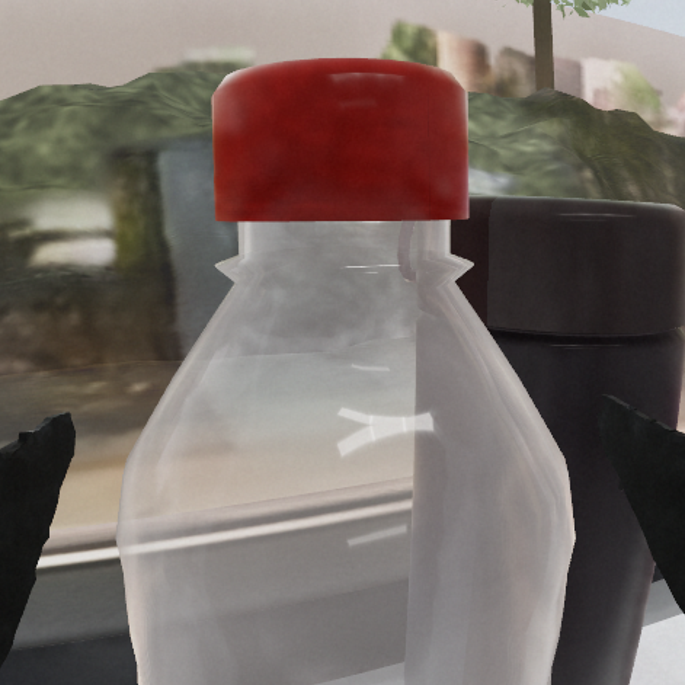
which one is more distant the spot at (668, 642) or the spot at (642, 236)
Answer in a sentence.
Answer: The spot at (668, 642) is the more distant one.
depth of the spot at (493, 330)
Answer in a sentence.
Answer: It's 160 mm away.
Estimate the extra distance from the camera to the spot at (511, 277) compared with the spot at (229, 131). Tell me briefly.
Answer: By about 73 mm.
